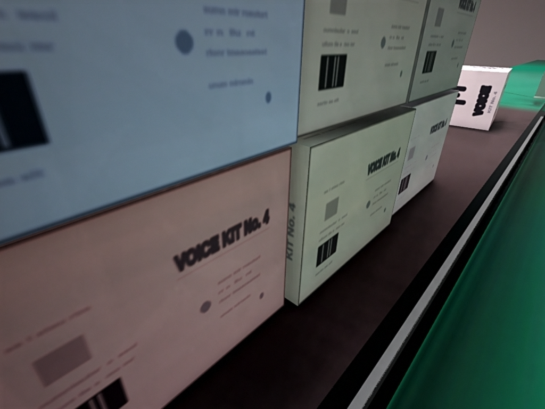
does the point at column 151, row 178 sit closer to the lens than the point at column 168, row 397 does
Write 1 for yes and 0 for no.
1
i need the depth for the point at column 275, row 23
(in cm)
about 11.8 cm
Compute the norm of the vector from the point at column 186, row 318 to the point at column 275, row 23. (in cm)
about 12.9 cm
